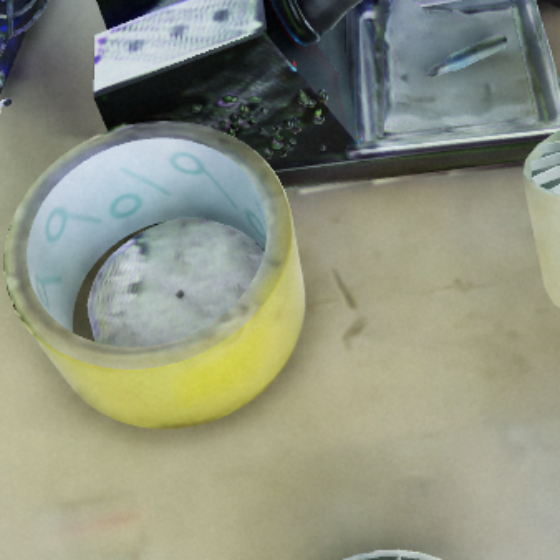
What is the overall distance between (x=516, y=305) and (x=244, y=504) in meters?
0.111

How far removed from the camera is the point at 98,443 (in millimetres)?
316

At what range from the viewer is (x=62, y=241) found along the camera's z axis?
0.324 metres

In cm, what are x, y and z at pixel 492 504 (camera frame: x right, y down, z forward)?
(6.5, 6.8, 29.2)

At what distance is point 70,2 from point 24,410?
0.603 feet

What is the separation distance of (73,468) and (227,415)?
2.08 inches

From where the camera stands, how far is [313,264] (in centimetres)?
34.1

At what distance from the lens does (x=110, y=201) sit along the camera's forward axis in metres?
0.334

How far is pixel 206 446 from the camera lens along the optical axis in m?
0.311

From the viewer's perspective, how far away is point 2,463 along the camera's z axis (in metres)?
0.316

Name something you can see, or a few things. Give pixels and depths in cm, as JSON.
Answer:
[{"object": "yellow tape roll", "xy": [189, 380], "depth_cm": 28.4}]

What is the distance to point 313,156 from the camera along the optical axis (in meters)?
0.344

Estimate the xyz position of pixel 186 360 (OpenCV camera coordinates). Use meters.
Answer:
(-0.026, 0.023, 0.274)

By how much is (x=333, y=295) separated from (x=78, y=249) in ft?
0.292

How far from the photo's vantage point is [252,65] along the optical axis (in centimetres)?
30.3
